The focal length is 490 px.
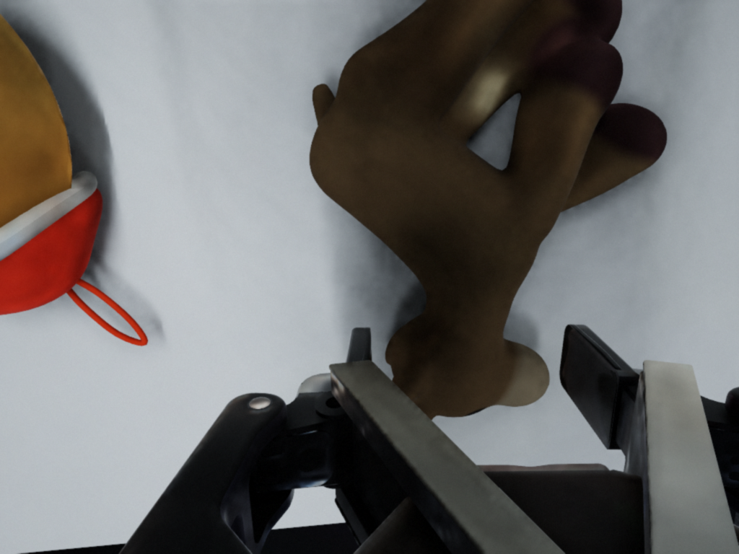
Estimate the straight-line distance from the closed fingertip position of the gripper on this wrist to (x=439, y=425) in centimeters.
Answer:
11.6

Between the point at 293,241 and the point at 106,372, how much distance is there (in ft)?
0.41

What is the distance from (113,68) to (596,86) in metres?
0.20

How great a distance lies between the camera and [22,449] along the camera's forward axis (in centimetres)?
27.8

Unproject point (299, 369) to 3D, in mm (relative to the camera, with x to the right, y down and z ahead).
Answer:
(-37, 49, 262)

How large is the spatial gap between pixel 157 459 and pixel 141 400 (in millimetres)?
38

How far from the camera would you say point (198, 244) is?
242 mm

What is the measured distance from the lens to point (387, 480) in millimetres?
100

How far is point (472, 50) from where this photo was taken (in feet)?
0.58

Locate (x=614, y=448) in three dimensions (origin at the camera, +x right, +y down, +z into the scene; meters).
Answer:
(0.066, 0.046, 0.133)

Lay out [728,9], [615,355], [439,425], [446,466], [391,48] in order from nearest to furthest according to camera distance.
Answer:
1. [446,466]
2. [615,355]
3. [391,48]
4. [728,9]
5. [439,425]

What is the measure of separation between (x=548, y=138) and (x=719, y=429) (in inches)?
4.75

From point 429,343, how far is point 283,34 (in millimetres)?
147

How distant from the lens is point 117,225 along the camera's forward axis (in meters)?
0.24

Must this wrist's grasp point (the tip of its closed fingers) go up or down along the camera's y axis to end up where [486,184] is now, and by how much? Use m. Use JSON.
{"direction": "up", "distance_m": 0.059}

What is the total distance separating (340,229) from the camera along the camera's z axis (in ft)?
0.78

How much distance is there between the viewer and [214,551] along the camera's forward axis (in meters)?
0.08

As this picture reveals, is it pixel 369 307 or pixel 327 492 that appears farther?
pixel 327 492

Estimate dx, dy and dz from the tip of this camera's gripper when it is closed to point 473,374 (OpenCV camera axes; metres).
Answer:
(0.009, 0.016, 0.032)

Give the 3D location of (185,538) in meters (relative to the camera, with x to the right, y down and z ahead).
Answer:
(-0.029, 0.042, 0.078)

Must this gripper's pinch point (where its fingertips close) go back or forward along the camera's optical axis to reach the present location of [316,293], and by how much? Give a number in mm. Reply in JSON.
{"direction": "forward", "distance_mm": 79}

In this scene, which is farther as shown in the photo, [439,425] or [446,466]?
[439,425]

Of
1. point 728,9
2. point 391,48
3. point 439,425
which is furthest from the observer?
point 439,425

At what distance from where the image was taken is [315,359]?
0.852 feet

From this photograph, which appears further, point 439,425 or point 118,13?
point 439,425

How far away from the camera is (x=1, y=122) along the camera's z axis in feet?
0.56

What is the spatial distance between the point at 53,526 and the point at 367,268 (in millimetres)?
247
